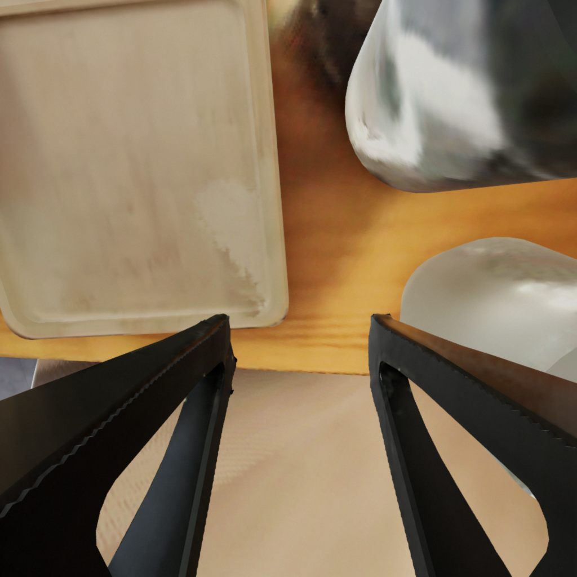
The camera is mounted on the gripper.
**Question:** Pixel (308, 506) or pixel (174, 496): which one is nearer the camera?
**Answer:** Pixel (174, 496).

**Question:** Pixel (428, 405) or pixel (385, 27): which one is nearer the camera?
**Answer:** Pixel (385, 27).

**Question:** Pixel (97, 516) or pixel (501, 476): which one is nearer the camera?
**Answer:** Pixel (97, 516).

